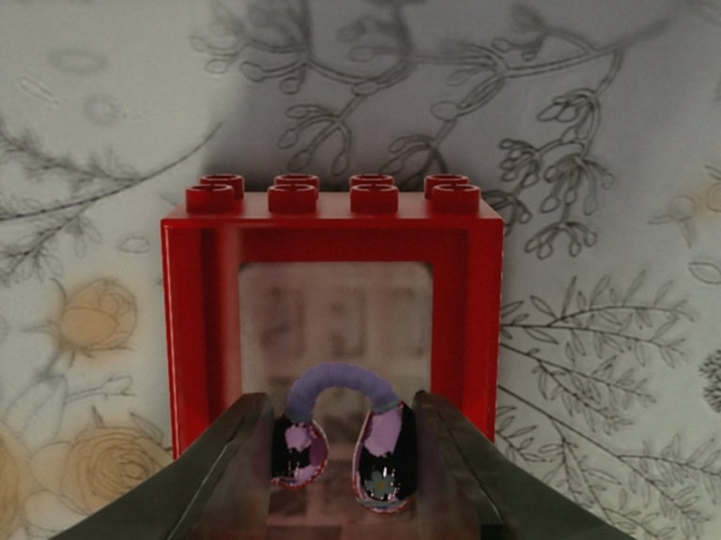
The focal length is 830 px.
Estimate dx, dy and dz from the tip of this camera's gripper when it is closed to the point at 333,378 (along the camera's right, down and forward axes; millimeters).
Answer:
(-1, -1, -1)

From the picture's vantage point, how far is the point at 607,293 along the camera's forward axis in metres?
0.194

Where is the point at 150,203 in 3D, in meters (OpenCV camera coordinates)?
(-0.047, -0.015, 0.187)

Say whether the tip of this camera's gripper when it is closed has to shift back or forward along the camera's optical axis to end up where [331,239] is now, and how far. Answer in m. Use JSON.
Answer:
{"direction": "forward", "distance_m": 0.043}

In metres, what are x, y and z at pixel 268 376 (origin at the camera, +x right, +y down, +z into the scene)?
(-0.022, 0.025, 0.194)

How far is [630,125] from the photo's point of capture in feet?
0.607

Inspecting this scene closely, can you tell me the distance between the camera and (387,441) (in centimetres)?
14.0

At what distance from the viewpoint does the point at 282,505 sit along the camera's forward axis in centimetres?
20.2

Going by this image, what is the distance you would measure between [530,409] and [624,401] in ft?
0.075

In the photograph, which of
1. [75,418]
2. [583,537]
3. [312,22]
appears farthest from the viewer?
[75,418]

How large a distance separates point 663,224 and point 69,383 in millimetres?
144

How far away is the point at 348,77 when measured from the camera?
18.2 cm

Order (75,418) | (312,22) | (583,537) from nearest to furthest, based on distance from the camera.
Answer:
(583,537) → (312,22) → (75,418)

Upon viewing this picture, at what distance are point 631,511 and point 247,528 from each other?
123 millimetres

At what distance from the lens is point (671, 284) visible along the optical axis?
7.64 inches

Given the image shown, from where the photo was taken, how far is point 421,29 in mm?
180

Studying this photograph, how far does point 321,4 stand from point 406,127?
0.106 feet

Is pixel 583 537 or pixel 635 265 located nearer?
pixel 583 537

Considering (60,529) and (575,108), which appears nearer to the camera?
(575,108)

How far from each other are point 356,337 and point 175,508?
0.341ft

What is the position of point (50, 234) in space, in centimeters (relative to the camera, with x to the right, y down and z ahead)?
(-7.0, -0.8, 18.9)

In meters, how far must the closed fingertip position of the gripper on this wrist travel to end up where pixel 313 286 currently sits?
0.049

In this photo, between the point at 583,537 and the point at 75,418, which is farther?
the point at 75,418

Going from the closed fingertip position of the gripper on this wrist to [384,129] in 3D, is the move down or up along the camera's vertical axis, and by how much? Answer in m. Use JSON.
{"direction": "up", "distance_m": 0.051}

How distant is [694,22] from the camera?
0.591 feet

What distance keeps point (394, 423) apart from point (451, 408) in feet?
0.036

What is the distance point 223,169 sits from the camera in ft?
0.610
